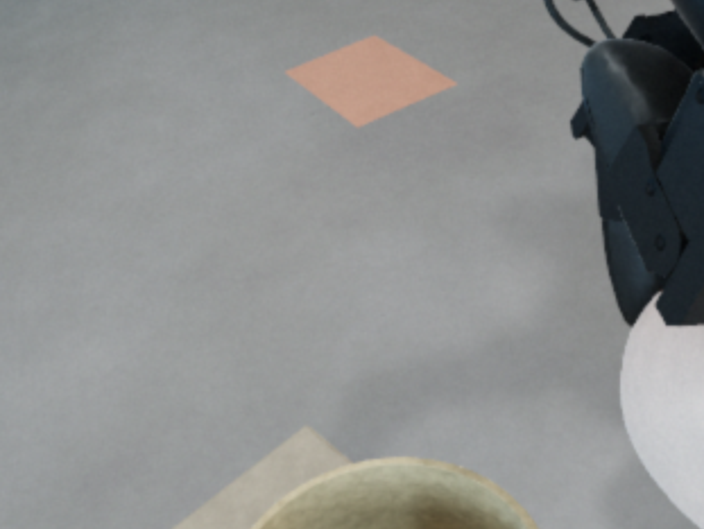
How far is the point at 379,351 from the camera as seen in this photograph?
5.227 ft

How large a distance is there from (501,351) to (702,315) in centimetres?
142.0

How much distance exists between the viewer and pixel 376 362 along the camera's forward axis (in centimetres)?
157.2

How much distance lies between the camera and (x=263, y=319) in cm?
172.8

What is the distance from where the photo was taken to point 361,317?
167.3cm

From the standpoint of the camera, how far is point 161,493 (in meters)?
1.443

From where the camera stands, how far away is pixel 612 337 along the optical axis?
58.91 inches

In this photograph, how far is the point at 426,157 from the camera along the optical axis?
6.746 feet

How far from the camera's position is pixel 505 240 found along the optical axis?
176.1 centimetres

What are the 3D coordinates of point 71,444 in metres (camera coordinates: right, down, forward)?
(-0.526, 0.320, 1.578)

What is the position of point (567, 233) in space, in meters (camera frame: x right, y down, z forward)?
(0.427, -0.063, 1.740)

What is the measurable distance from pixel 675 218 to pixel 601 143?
28 mm

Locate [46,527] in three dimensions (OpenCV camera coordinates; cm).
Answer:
(-53.8, 43.8, 143.6)

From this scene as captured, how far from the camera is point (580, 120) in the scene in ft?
0.662
